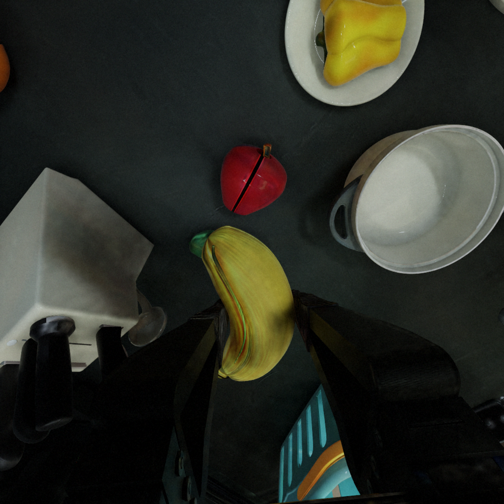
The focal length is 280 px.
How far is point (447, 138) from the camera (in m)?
0.223
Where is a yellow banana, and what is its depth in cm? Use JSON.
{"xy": [231, 249], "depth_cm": 11.2}
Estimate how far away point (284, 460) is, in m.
0.384
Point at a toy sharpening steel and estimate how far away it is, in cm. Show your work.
Location: (50, 335)
Endpoints: (52, 315), (52, 429)
Apparent size = 429 − 315 = 114 px
True size ≈ 5.7 cm
Depth = focal length × true size / apparent size = 280 × 5.7 / 114 = 14.0 cm
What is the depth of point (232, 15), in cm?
20.4
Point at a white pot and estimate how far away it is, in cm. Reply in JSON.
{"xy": [413, 191], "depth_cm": 26.3}
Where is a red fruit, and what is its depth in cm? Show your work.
Location: (235, 165)
Endpoints: (222, 197), (249, 144)
Apparent size = √((249 − 222)² + (197 − 144)²) = 59 px
True size ≈ 4.7 cm
Depth = focal length × true size / apparent size = 280 × 4.7 / 59 = 22.3 cm
